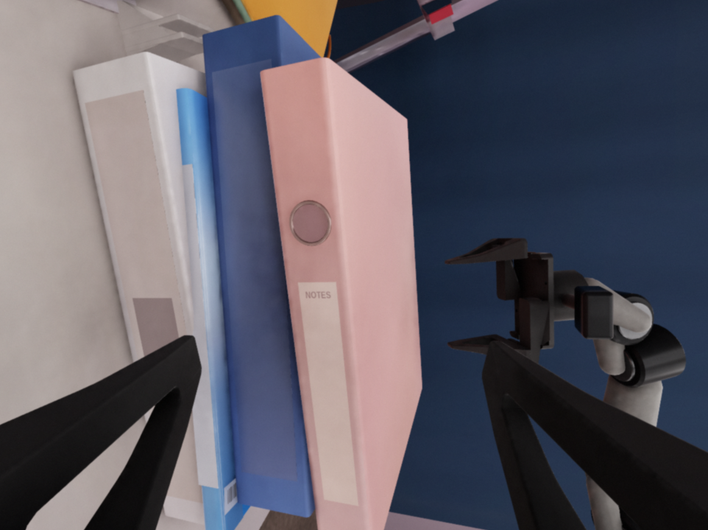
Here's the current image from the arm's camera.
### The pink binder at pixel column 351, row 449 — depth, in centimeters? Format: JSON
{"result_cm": 24.4}

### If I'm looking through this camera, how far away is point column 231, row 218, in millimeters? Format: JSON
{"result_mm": 259}

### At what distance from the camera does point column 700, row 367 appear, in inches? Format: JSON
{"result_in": 53.1}

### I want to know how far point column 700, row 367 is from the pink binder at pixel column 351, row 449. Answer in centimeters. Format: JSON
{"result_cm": 162.2}

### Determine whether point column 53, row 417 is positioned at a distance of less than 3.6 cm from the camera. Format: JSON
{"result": false}

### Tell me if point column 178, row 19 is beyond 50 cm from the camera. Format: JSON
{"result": false}

